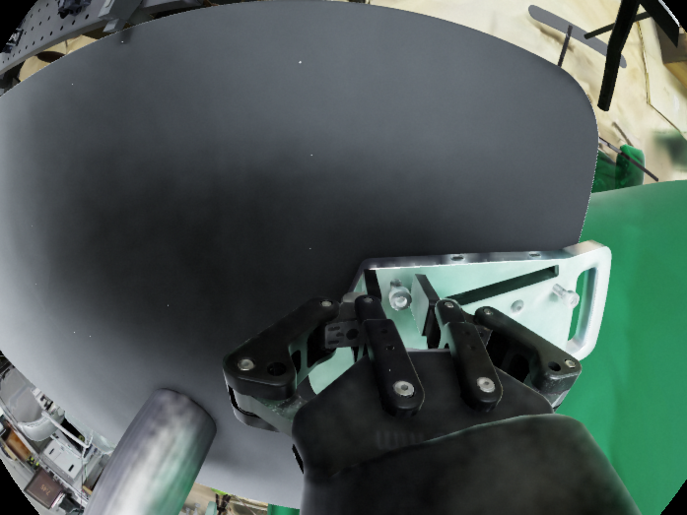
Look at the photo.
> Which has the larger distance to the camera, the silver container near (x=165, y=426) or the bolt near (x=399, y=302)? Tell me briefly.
Looks like the silver container.
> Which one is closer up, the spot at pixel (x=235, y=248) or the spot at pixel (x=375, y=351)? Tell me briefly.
The spot at pixel (x=375, y=351), by the look of it.
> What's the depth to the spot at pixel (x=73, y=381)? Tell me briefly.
About 11.7 inches from the camera.
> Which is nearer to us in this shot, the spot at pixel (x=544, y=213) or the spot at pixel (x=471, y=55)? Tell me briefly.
The nearer one is the spot at pixel (x=471, y=55).
